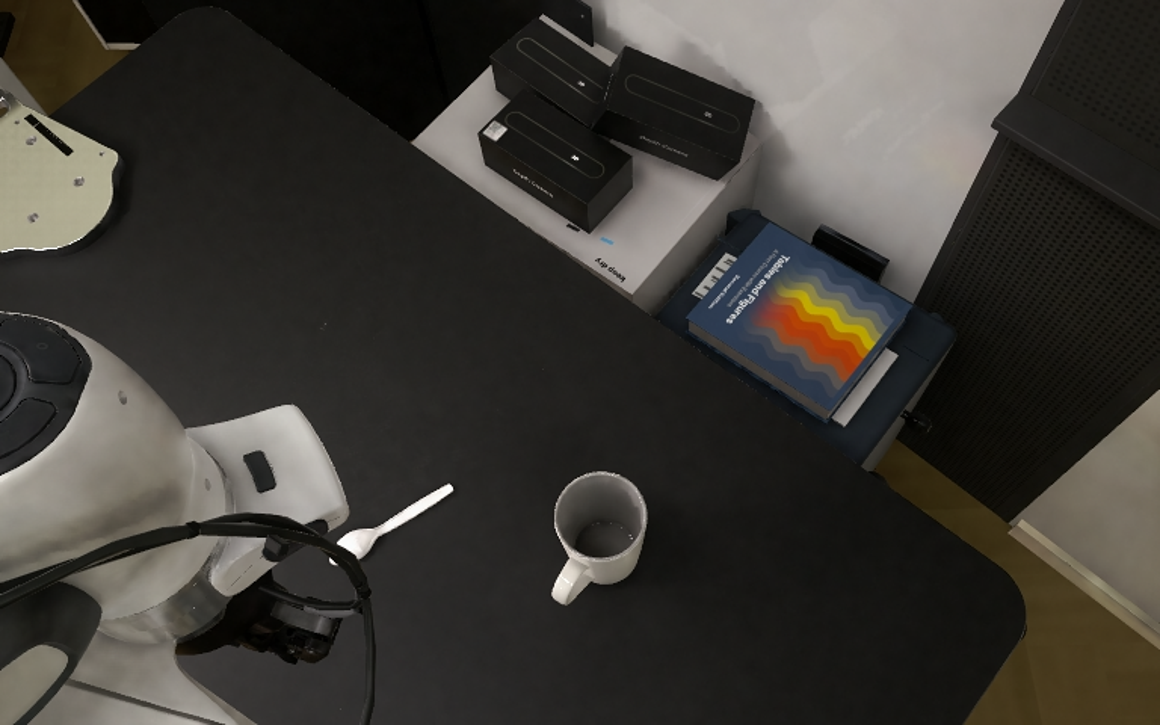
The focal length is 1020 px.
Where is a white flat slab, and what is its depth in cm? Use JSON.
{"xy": [849, 410], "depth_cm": 137.9}
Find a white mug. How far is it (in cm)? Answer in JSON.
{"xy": [598, 552], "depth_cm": 103.8}
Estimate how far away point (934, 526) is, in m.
1.036
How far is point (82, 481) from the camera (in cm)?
34.2
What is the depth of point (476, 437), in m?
1.106
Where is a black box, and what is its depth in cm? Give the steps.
Location: (636, 86)
Opposite edges: (603, 86), (744, 142)
Size in the image = √((744 - 603)² + (142 - 86)²) = 152 px
Physical size ≈ 21.0 cm
Distance = focal length × physical size / size in the image = 1020 × 21.0 / 152 = 140.9 cm
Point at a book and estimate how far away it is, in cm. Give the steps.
Location: (828, 307)
Opposite edges: (726, 272), (871, 366)
Size in the image = √((871 - 726)² + (366 - 272)²) = 173 px
Physical size ≈ 24.0 cm
Distance = focal length × physical size / size in the image = 1020 × 24.0 / 173 = 141.5 cm
